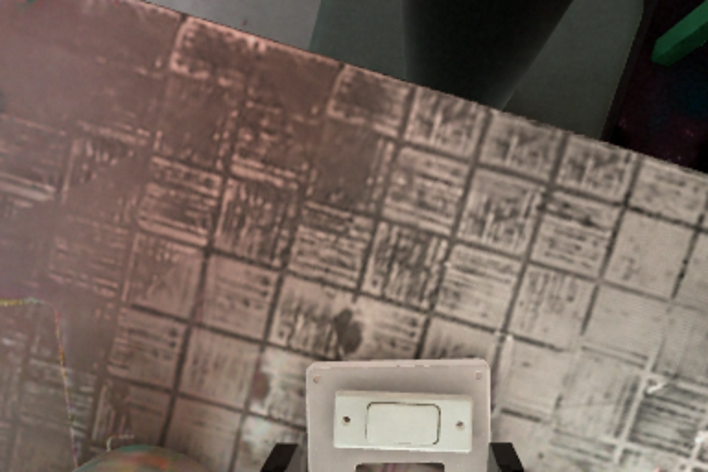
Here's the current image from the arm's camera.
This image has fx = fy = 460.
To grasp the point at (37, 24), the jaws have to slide left.
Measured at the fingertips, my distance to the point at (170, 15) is 20.0 centimetres.
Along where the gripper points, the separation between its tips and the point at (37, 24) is 5.8 centimetres.
